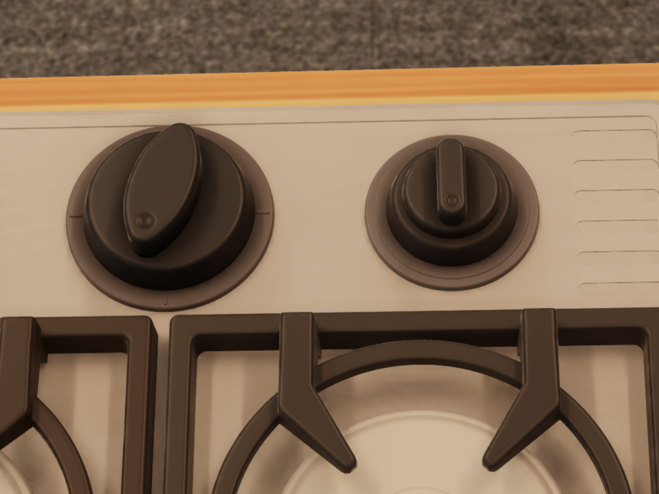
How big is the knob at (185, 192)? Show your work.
Actual span ≈ 4.7 cm
Edge pixels: (108, 270), (227, 151)
Apparent span = √((227 - 108)² + (270 - 151)²) = 168 px
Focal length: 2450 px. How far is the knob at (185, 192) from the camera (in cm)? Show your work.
Distance = focal length × actual span / apparent span = 2450 × 4.7 / 168 = 68.5 cm
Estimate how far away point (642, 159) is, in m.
0.687
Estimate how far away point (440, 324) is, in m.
0.655
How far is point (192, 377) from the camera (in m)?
0.655
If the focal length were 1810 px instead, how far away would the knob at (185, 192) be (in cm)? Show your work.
Distance = focal length × actual span / apparent span = 1810 × 4.7 / 168 = 50.6 cm
